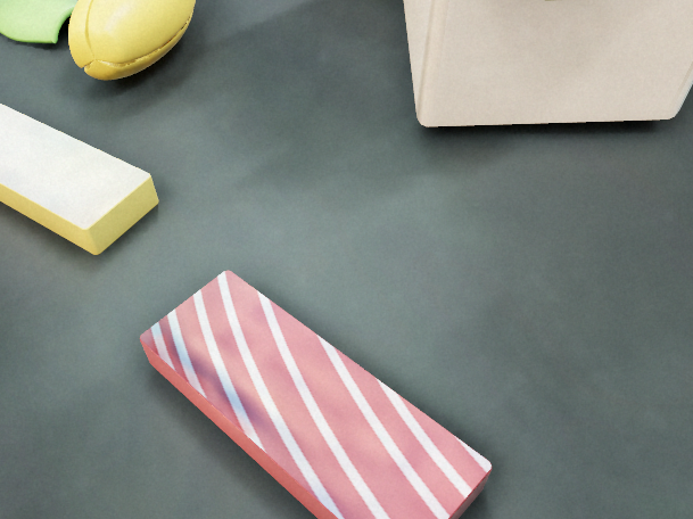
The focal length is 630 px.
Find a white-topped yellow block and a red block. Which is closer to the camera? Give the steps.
White-topped yellow block: at (107, 204), depth ~ 17.3 cm
Red block: at (316, 434), depth ~ 12.6 cm
Compare the depths: 12.6 < 17.3
Closer to the camera: red block
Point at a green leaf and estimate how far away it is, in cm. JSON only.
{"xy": [11, 18], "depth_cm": 25.0}
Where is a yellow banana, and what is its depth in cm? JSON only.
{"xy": [151, 6], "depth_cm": 20.9}
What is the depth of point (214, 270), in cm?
17.0
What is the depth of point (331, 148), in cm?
19.6
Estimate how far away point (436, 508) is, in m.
0.115
